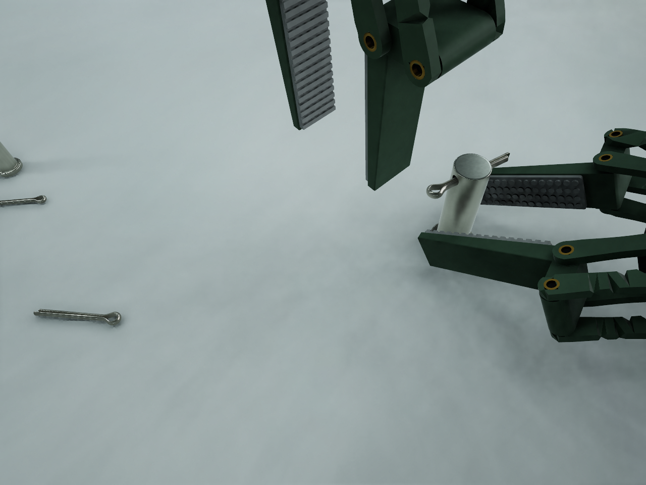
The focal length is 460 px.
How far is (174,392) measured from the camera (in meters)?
0.241

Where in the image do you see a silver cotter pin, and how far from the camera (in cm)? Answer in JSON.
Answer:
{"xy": [432, 195], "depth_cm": 23.1}

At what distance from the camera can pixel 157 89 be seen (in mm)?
398

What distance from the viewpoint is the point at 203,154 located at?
346mm

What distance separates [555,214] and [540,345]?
9.5 cm

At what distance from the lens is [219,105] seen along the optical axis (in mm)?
380

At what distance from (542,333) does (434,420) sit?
0.258 feet

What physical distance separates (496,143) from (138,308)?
0.890ft

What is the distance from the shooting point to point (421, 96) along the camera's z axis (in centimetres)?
17.9

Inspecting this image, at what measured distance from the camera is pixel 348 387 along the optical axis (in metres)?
0.238

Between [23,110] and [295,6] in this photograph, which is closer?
[295,6]

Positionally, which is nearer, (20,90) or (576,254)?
(576,254)

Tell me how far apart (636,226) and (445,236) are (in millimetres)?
139

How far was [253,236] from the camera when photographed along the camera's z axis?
299 mm

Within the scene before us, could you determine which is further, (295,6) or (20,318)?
(20,318)

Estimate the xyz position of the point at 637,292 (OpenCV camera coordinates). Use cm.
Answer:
(11.8, 1.9, 17.1)

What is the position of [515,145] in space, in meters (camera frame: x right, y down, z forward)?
(0.141, -0.071, 0.334)

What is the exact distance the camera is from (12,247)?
0.304 meters
